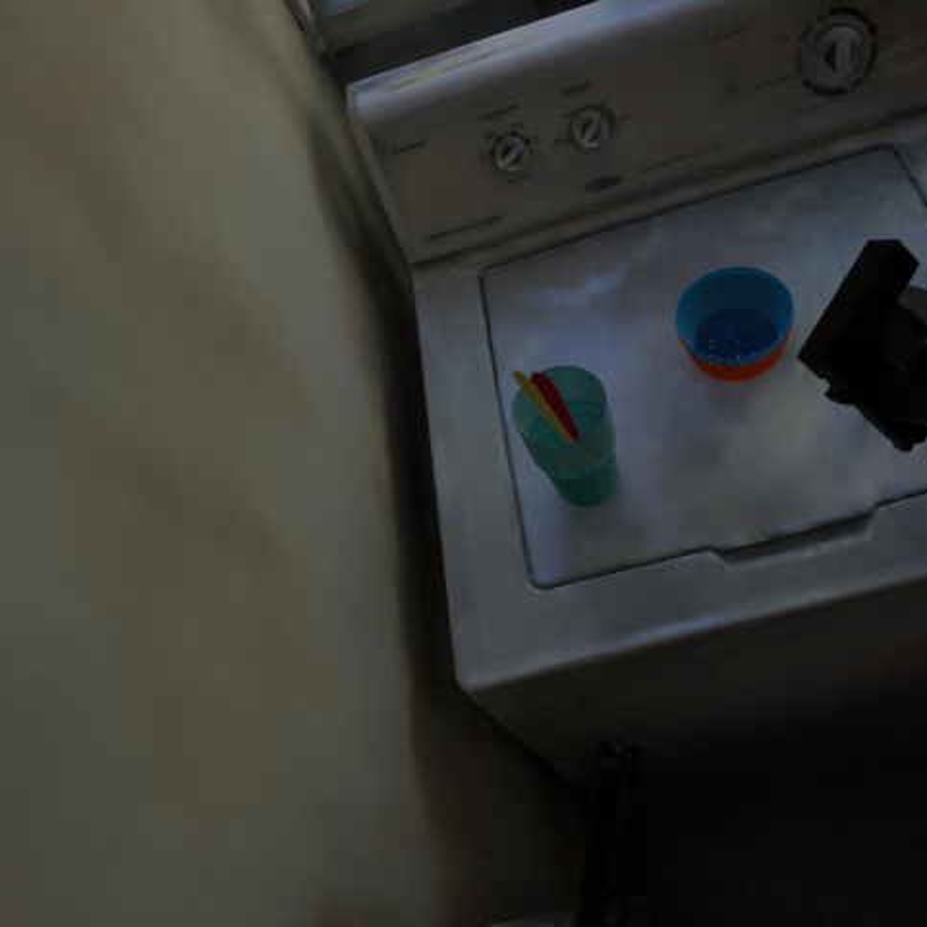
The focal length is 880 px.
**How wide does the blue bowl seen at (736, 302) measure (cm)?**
12.1

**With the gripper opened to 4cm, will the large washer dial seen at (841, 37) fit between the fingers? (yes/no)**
No.

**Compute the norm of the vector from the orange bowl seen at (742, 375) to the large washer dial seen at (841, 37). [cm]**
39.1

